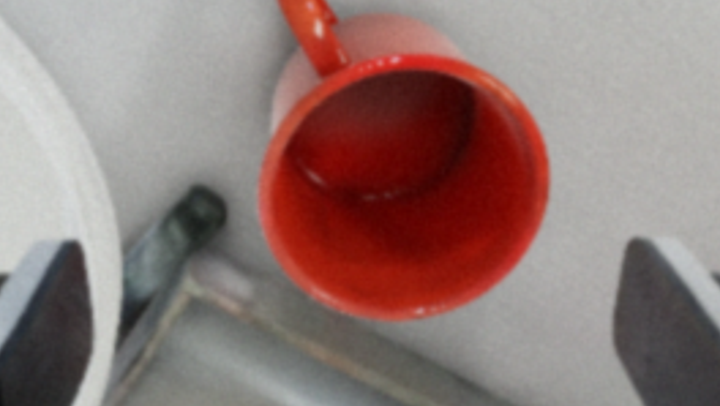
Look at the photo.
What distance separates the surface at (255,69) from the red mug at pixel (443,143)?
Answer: 8.1 centimeters
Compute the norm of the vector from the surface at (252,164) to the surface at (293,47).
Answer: 5.1 centimeters
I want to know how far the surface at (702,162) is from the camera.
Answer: 35.7 centimeters
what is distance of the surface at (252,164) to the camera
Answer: 33.6 centimeters
